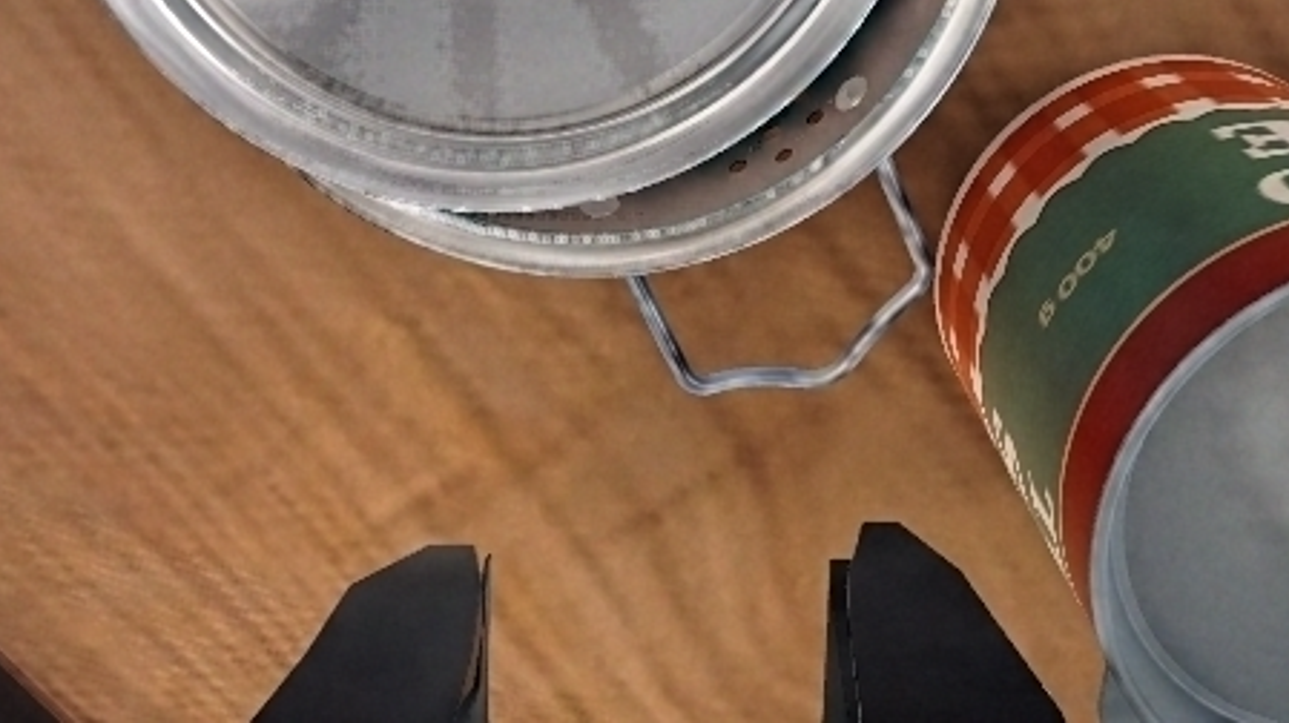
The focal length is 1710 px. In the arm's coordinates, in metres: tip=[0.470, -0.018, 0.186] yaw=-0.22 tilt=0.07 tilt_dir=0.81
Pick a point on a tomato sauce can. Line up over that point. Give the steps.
Tomato sauce can: pixel (1037, 328)
Going straight down, the gripper lands at: (629, 279)
Gap right in the image ~ 0.047 m
Gap up in the image ~ 0.011 m, after correcting for the viewing angle (in raw pixels, the point is below the landing spot)
Image right, in the arm's axes = (cos(yaw), sin(yaw)) = (cos(-0.22), sin(-0.22)) = (0.976, -0.218)
Image up, in the arm's axes = (-sin(yaw), cos(yaw)) = (0.218, 0.976)
Move = gap right * image right + gap up * image up = 0.047 * (0.976, -0.218) + 0.011 * (0.218, 0.976) = (0.048, 0.000) m
New position = tip + move = (0.470, -0.018) + (0.048, 0.000) = (0.518, -0.018) m
Length of the move = sqrt(0.048**2 + 0.000**2) = 0.048 m
Lined up already (within 0.02 m)? 0.048 >= 0.02, so no
